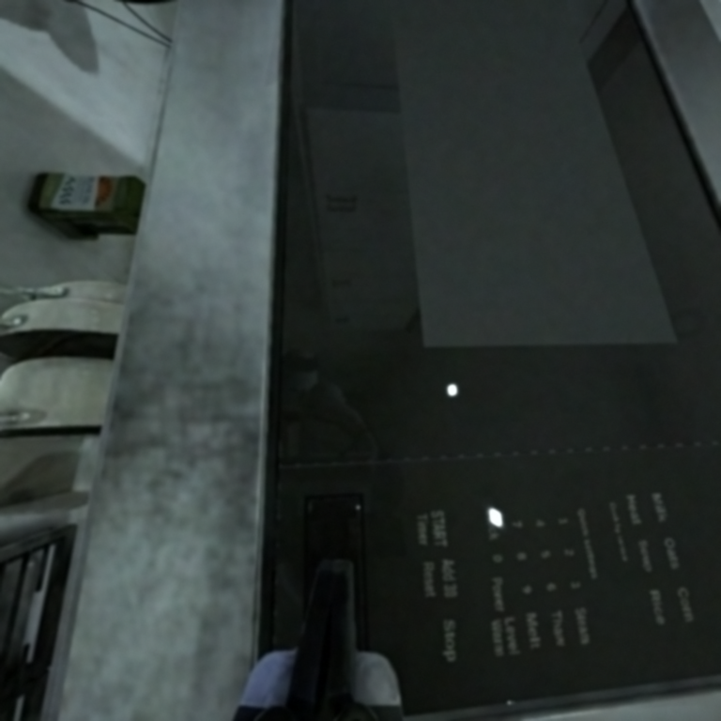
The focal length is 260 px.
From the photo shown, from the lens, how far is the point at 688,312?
6.81 inches

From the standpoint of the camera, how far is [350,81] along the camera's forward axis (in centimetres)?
19.9

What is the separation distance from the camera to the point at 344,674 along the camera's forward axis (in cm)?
6.8

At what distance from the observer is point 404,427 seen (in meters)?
0.142

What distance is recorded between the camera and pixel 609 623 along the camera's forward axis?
128 mm

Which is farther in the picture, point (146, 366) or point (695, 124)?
point (695, 124)

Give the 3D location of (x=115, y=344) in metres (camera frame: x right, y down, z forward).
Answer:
(-0.586, -0.039, 0.617)

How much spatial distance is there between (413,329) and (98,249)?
3.078 ft

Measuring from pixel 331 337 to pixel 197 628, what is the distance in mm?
146

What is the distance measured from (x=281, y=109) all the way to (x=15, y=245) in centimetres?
69.3

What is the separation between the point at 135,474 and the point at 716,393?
33.4 centimetres

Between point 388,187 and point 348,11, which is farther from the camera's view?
point 348,11

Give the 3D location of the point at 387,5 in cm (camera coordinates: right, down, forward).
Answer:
(2.3, -30.6, 22.2)

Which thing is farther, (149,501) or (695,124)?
(695,124)

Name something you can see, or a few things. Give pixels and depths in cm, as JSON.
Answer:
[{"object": "gas stove", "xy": [55, 605], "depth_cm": 52.3}, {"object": "green oil bottle", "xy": [93, 203], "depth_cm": 53.1}]

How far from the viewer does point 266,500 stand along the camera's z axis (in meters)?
0.137

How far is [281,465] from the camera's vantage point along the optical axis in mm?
133

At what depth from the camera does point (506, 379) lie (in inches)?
6.01
